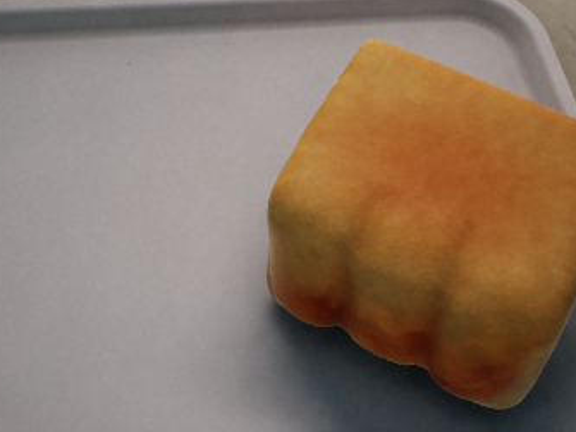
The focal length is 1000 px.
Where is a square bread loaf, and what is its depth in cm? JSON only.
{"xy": [447, 252], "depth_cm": 25.5}
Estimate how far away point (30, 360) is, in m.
0.283
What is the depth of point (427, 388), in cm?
29.0
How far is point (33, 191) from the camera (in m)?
0.318
